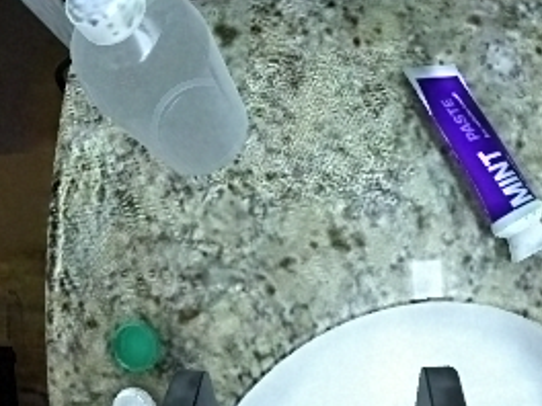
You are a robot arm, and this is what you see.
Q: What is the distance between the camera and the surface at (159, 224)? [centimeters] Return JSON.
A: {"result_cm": 30.6}
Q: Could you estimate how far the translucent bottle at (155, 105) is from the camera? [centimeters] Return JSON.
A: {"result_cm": 19.6}
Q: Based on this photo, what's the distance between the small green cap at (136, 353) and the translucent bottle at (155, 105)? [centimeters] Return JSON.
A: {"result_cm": 17.3}
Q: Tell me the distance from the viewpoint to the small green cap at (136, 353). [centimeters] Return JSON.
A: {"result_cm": 29.0}
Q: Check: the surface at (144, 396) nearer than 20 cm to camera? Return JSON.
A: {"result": false}
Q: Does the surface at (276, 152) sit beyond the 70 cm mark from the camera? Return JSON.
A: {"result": false}
